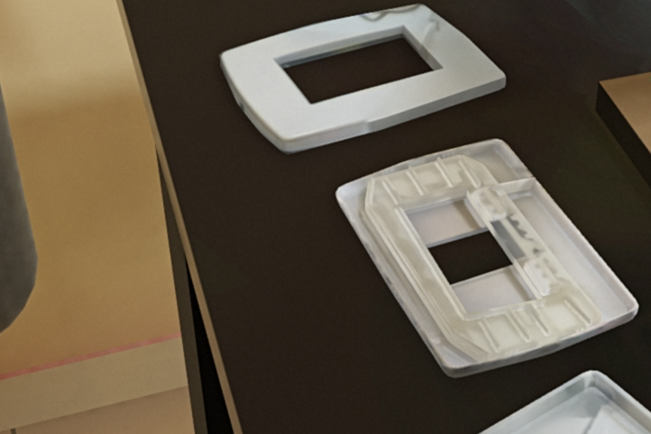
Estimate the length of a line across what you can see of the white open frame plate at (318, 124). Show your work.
Real span ≈ 11.9 cm
Opposite edges: (241, 108), (469, 40)
Apparent span = √((469 - 241)² + (108 - 40)²) = 238 px
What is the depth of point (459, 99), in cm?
66.8
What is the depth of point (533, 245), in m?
0.585
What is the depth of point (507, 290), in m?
0.571
